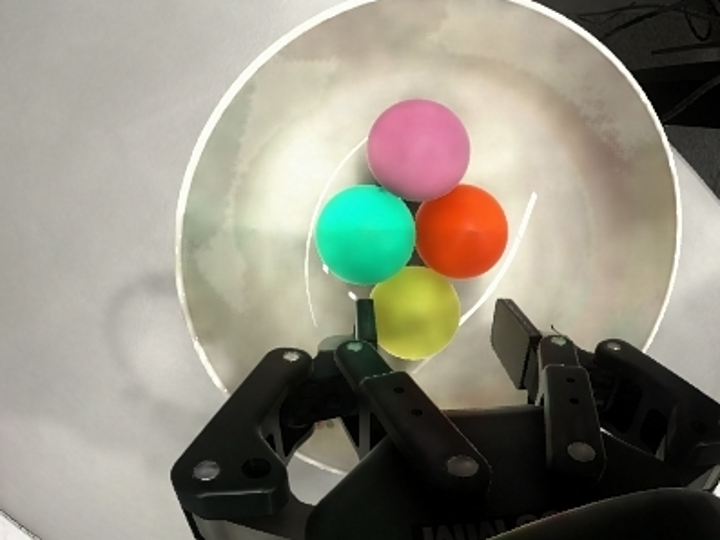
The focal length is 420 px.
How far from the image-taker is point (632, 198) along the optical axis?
0.140 metres

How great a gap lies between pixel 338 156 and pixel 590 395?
0.427 ft

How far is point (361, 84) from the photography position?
148mm

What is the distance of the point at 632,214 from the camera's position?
143 millimetres

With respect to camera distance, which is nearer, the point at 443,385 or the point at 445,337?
the point at 445,337

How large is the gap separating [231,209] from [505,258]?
4.92 inches

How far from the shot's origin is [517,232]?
18.7 cm

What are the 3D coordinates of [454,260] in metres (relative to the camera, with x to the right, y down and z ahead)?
(0.036, -0.004, 0.157)

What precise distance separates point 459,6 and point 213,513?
144mm

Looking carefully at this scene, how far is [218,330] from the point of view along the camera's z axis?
0.141 meters

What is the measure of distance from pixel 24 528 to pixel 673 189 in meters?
0.567

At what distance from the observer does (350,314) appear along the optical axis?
0.194 m

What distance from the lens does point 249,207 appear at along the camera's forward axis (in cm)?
15.4

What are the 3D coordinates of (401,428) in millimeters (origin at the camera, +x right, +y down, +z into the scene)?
(8, 33, 82)

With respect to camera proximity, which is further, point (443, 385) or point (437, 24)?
point (443, 385)

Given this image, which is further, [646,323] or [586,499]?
[646,323]

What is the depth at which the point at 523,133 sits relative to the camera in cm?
16.3
